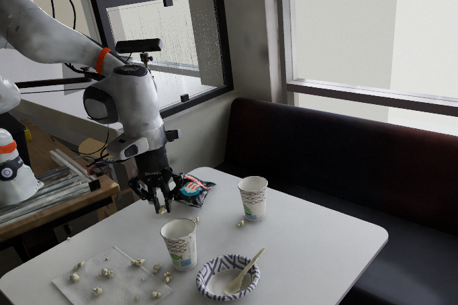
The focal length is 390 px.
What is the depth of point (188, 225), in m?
1.021
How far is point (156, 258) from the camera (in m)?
1.059
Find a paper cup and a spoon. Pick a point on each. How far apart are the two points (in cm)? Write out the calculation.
Paper cup: pixel (181, 244), depth ~ 95.8 cm
Spoon: pixel (238, 283), depth ~ 93.7 cm
Difference in the image plane ~ 16.4 cm
Depth difference = 95.8 - 93.7 = 2.1 cm
Straight-line distance = sqrt(difference in the image plane**2 + depth difference**2) = sqrt(16.4**2 + 2.1**2) = 16.5 cm
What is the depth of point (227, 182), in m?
1.397
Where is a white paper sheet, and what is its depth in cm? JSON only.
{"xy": [119, 295], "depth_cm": 94.8}
